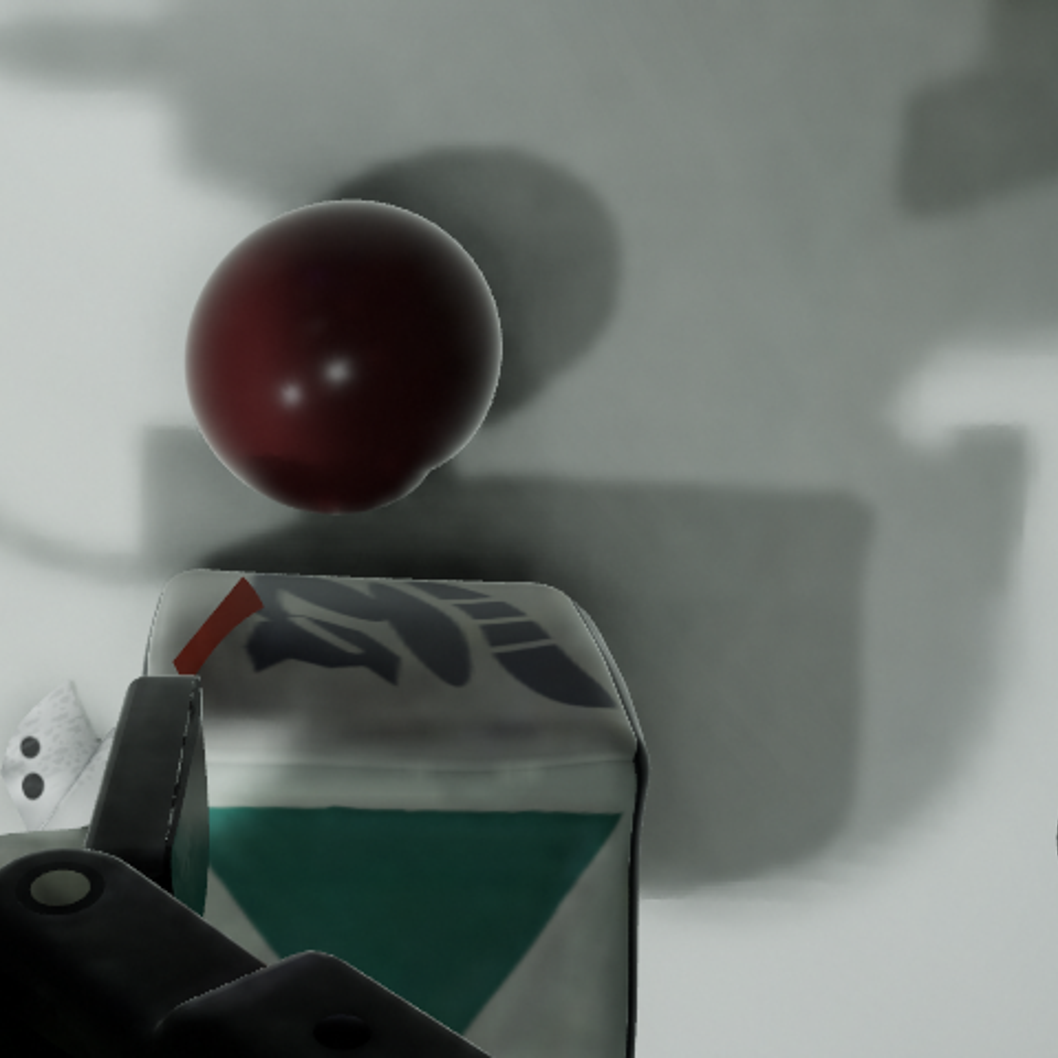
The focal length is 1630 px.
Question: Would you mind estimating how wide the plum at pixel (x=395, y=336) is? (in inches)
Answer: I'd estimate 2.1in.

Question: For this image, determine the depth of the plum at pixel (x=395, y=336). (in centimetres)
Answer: It's 25.5cm away.

